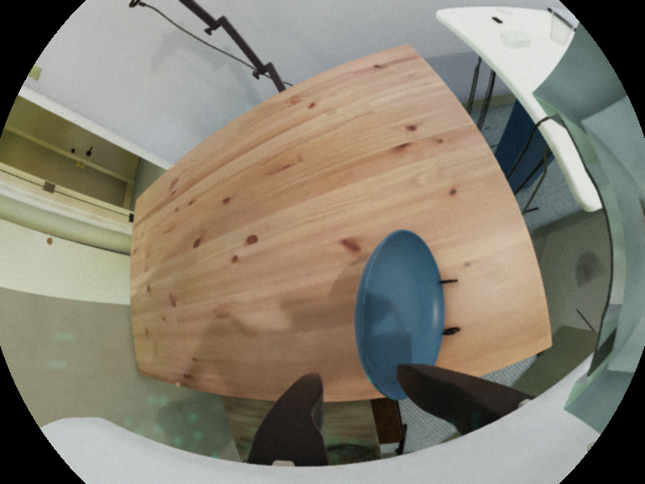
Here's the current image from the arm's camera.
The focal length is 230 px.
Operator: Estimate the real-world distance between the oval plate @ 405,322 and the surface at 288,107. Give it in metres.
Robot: Looks like 0.547 m.
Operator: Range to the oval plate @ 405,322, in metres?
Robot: The oval plate @ 405,322 sits about 0.265 m away.
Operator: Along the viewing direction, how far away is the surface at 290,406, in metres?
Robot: 0.073 m or so.
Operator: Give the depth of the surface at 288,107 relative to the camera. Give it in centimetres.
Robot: 52.4 cm or so.
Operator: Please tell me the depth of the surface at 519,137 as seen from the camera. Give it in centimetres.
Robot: 50.7 cm, roughly.
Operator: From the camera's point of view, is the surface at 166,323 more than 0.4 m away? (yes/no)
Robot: Yes
